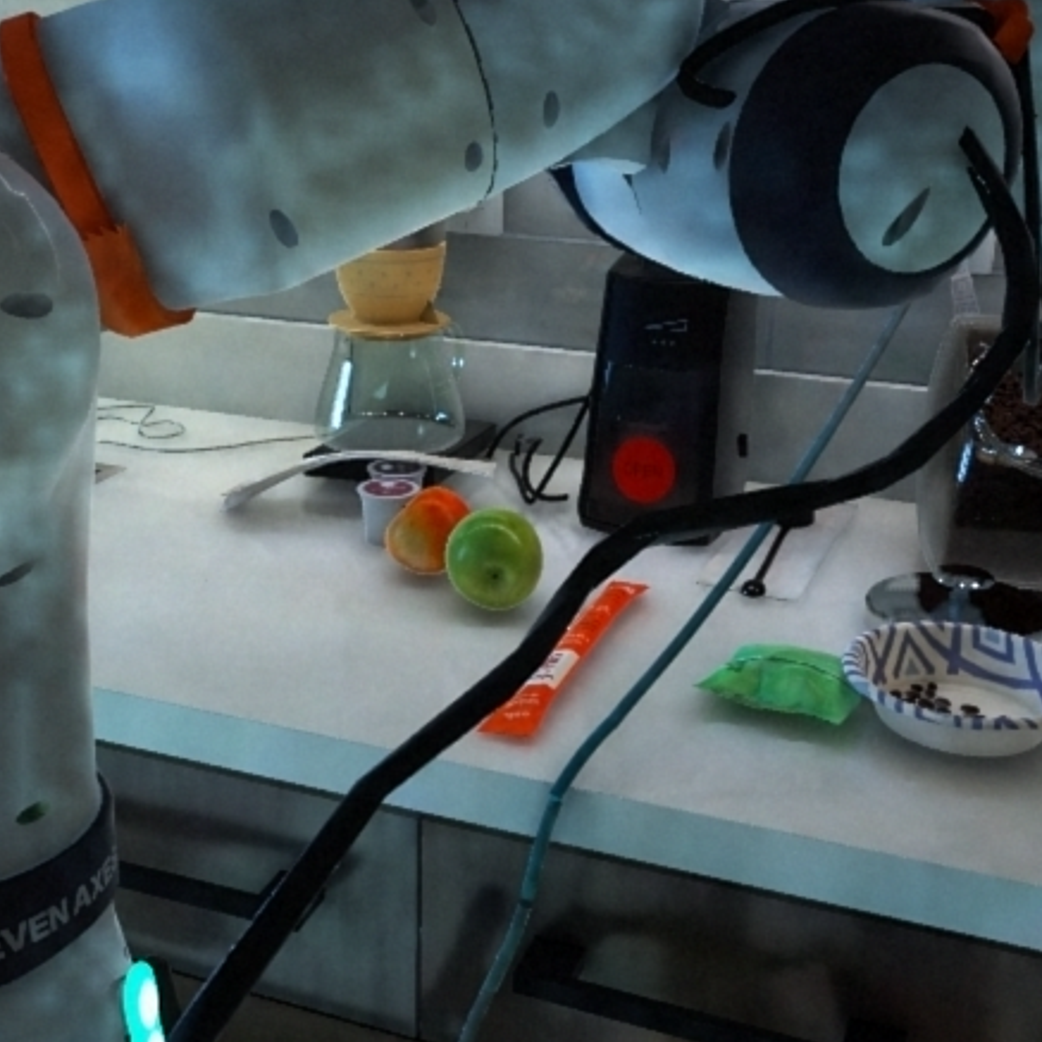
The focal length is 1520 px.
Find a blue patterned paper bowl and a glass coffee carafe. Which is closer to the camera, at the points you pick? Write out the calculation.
Blue patterned paper bowl: at (895, 659), depth ≈ 99.1 cm
Glass coffee carafe: at (356, 401), depth ≈ 134.7 cm
Compare the depths: 99.1 < 134.7
Closer: blue patterned paper bowl
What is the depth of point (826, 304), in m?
0.535
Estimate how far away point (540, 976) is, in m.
0.892
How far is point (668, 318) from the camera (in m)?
1.190
